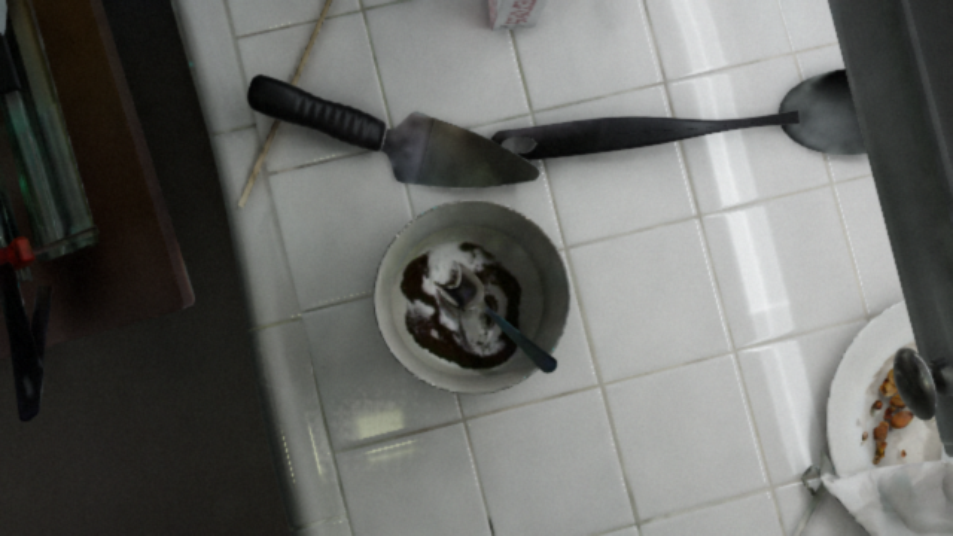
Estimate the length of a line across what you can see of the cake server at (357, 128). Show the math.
Real size: about 21.5 cm
Edges: (248, 89), (513, 184)
Apparent size = sqrt((513 - 248)^2 + (184 - 89)^2) = 282 px
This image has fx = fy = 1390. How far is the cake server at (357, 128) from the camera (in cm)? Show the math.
Distance from the camera = focal length * real size / apparent size = 1390 * 21.5 / 282 = 106.0 cm
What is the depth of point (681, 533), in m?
1.091
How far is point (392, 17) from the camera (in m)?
1.109
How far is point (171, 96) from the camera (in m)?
2.020
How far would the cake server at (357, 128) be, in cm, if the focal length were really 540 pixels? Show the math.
Distance from the camera = focal length * real size / apparent size = 540 * 21.5 / 282 = 41.2 cm
